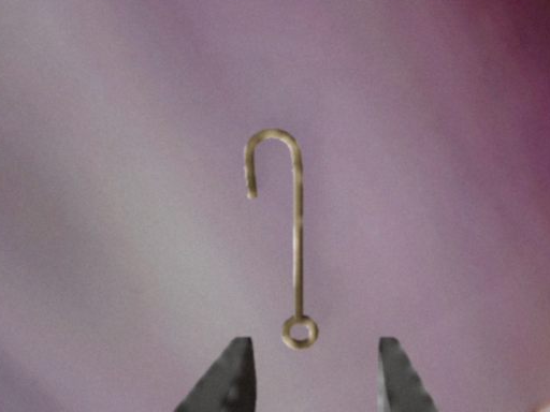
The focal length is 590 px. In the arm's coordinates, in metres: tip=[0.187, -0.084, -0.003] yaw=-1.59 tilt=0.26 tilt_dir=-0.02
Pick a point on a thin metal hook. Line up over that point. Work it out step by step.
Thin metal hook: at (290, 138)
Going straight down, the gripper lands at: (322, 300)
Gap right in the picture ≈ -0.006 m
Gap up in the picture ≈ 0.037 m
Picture right, in the arm's axes = (cos(yaw), sin(yaw)) = (cos(-1.59), sin(-1.59)) = (-0.019, -1.000)
Picture up, in the arm's axes = (-sin(yaw), cos(yaw)) = (1.000, -0.019)
Move = gap right × picture right + gap up × picture up = -0.006 × (-0.019, -1.000) + 0.037 × (1.000, -0.019) = (0.037, 0.005) m
New position = tip + move = (0.187, -0.084) + (0.037, 0.005) = (0.224, -0.079) m
Distance to move = √(0.037² + 0.005²) = 0.037 m
Lined up before the move (within 0.02 m)? 0.037 ≥ 0.02, so no
